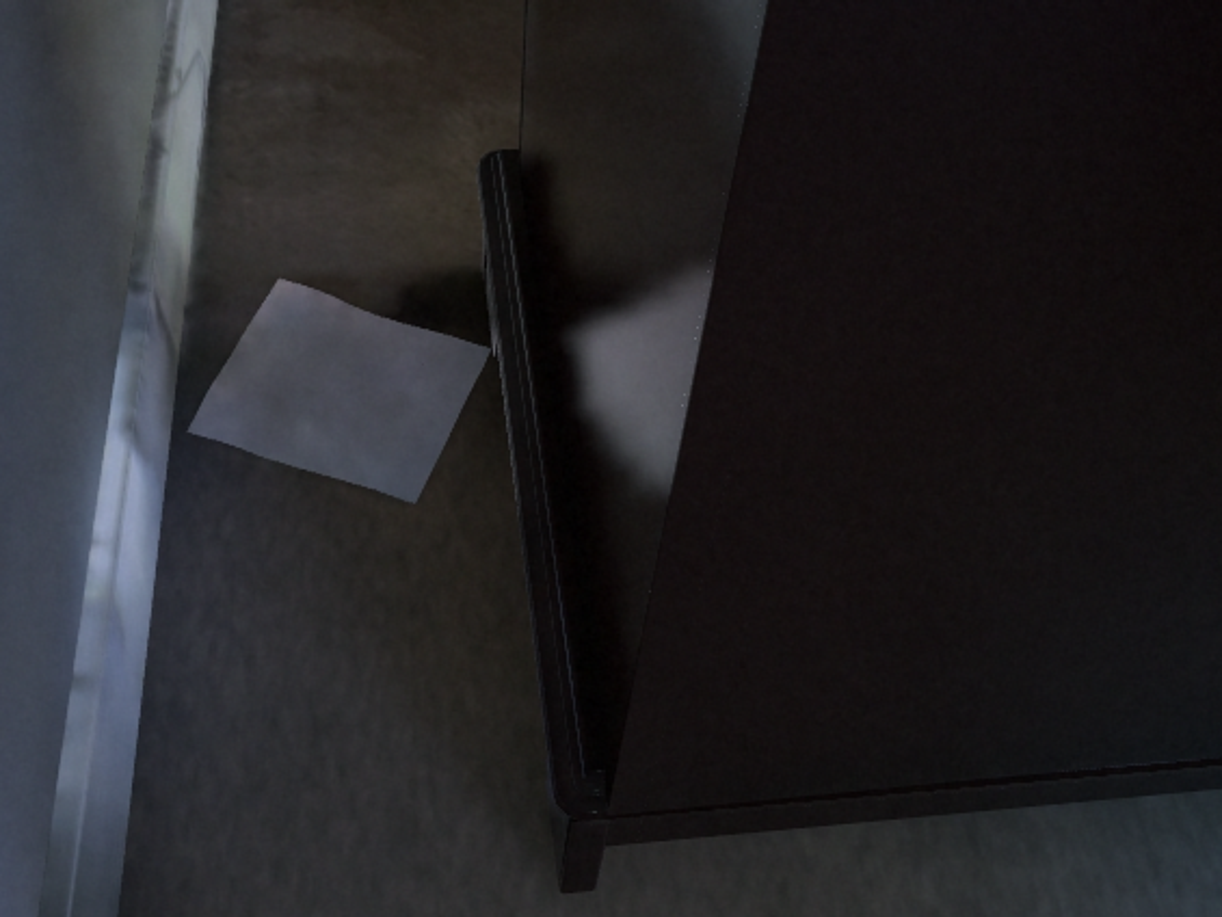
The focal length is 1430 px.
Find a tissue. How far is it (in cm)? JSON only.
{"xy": [349, 368], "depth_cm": 101.1}
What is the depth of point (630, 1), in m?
0.513
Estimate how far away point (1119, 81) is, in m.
0.369
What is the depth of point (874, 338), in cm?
44.0
